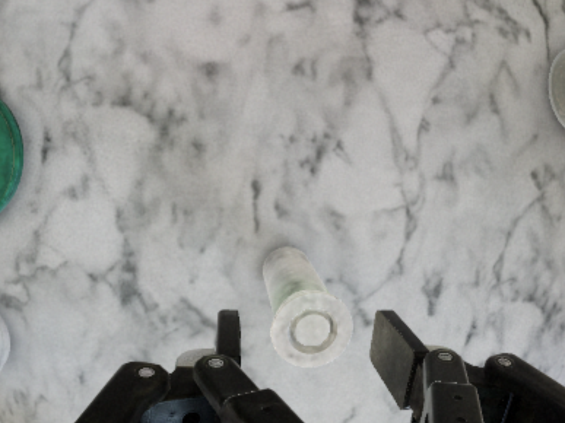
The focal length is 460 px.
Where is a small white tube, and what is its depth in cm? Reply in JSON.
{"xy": [286, 274], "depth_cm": 22.1}
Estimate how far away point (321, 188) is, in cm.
26.0
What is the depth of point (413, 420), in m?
0.128
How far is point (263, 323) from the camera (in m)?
0.280
